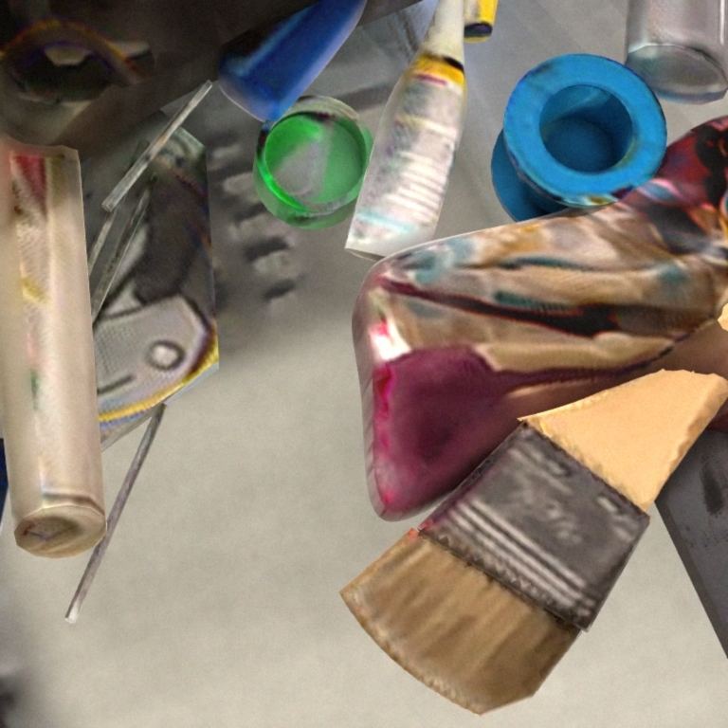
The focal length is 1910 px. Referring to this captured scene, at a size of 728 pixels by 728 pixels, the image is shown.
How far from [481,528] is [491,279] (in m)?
0.061

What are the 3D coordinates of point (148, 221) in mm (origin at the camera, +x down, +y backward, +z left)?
(-35, -470, 53)

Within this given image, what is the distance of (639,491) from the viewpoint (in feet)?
1.433

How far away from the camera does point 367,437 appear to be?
452 mm

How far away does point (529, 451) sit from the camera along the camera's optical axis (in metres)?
0.442

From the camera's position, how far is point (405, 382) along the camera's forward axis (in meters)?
0.442

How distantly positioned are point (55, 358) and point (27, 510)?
36mm

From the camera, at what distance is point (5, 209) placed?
43.6cm

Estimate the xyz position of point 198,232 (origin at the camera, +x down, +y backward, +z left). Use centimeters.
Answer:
(-3.2, -47.0, 4.1)

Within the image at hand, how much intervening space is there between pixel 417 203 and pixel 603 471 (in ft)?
0.269

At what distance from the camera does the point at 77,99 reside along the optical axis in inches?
17.15

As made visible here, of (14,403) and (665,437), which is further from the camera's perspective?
(665,437)

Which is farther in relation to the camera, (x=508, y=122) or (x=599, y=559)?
(x=508, y=122)

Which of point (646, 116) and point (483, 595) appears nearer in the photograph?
point (483, 595)

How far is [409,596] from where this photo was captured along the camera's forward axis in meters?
0.435

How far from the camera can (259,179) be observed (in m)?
0.476

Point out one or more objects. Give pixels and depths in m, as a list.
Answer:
- blue spool [562, 150]: 0.485 m
- blue cylinder [286, 67]: 0.465 m
- paint brush [496, 622]: 0.431 m
- green cylinder [319, 156]: 0.482 m
- thin metal rod [117, 508]: 0.439 m

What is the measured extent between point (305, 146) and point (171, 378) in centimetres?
7.2
